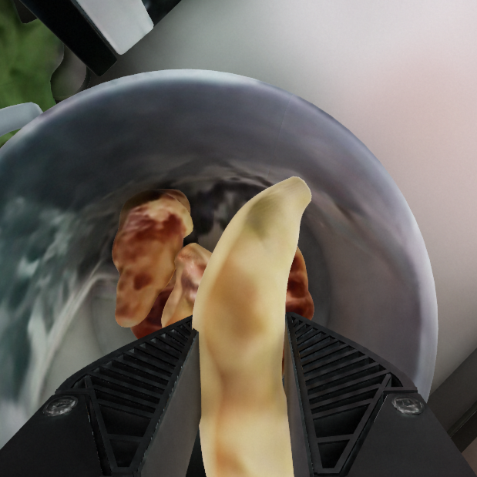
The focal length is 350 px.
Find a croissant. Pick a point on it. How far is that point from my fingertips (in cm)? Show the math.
Where the fingertips would meet: pixel (245, 351), depth ≈ 11.6 cm
Croissant: pixel (146, 247), depth ≈ 21.0 cm
Forward = object depth - fingertip depth = 21.0 - 11.6 = 9.4 cm
Right of the fingertips ≈ -6.4 cm
Down from the fingertips ≈ -2.9 cm
Straight-line distance = √(forward² + right² + down²) = √(9.4² + (-6.4)² + (-2.9)²) = 11.7 cm
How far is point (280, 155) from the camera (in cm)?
20.1
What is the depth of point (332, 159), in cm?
17.1
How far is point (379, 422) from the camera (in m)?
0.063
